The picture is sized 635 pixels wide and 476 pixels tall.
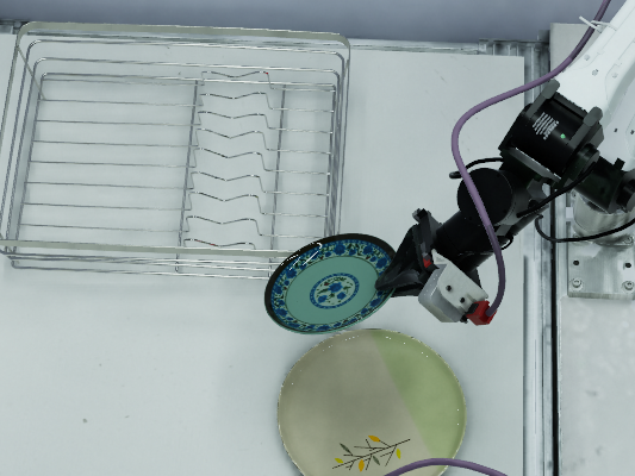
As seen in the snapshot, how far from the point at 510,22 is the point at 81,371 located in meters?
0.715

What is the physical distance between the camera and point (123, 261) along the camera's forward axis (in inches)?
84.88

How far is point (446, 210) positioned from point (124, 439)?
1.568 ft

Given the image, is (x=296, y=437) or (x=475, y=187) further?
(x=296, y=437)

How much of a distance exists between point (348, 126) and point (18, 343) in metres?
0.487

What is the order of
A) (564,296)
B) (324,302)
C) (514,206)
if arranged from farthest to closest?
(564,296) > (324,302) > (514,206)

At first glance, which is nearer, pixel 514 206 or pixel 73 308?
pixel 514 206

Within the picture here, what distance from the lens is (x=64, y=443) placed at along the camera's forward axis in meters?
2.101

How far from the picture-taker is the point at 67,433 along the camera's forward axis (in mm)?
2107

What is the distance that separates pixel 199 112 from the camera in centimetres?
221.7

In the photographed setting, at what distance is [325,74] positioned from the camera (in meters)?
2.358

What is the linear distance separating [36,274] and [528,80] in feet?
2.169

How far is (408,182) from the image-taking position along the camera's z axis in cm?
227.4

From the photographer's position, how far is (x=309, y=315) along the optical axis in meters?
2.001

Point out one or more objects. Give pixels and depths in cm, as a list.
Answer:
- wire dish rack (95, 246): 210.5 cm
- small teal green plate (344, 279): 202.9 cm

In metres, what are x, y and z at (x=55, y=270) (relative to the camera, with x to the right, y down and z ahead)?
(-0.305, 0.038, 2.183)

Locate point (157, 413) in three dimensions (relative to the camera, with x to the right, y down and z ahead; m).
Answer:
(-0.180, 0.199, 2.119)

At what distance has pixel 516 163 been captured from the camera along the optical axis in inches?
72.99
